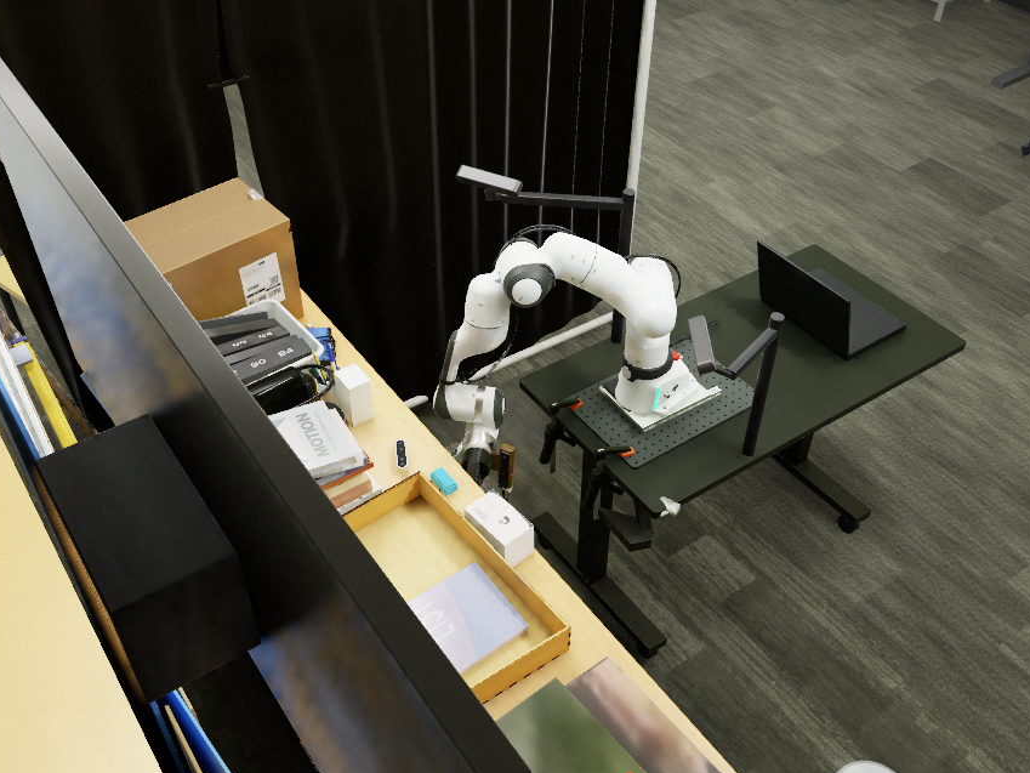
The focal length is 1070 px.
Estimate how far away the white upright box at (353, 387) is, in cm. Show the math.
Physical span ≈ 14.4 cm
Opposite edges: (350, 365), (358, 424)
Span in pixels = √((358 − 350)² + (424 − 365)²) = 60 px
Distance = focal length × physical span ÷ span in pixels = 1070 × 14.4 ÷ 60 = 256.8 cm
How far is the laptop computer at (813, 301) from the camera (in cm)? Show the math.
Physical span ≈ 40.4 cm
Opposite edges: (758, 265), (879, 344)
Span in pixels = √((879 − 758)² + (344 − 265)²) = 145 px
Distance = focal length × physical span ÷ span in pixels = 1070 × 40.4 ÷ 145 = 298.1 cm
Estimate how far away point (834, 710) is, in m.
3.04
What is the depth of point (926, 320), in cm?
311.9
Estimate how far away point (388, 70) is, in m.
3.10
